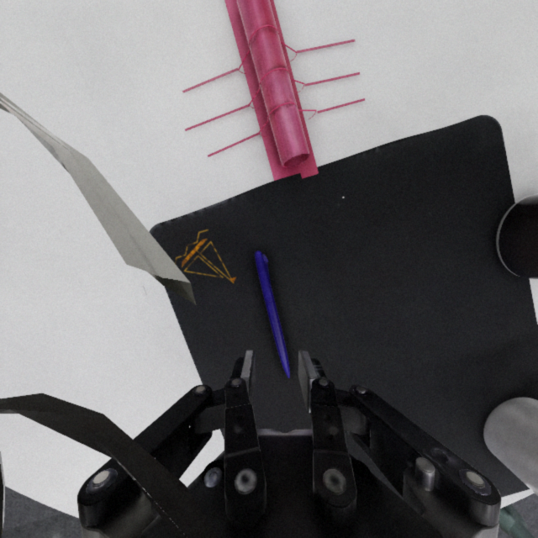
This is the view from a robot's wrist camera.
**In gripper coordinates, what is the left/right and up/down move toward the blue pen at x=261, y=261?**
1.3 cm left, 7.3 cm up.

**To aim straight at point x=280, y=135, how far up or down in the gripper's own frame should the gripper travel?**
18.4 cm up.

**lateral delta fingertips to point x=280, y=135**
0.4 cm right.

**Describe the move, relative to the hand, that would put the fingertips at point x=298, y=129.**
2.0 cm right, 18.8 cm up, 4.2 cm forward.

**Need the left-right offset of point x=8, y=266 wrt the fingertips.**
27.7 cm left.

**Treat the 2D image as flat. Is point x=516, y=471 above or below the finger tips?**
Below.

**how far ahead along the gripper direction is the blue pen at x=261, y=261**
5.9 cm.

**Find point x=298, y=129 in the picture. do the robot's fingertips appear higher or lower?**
Lower.

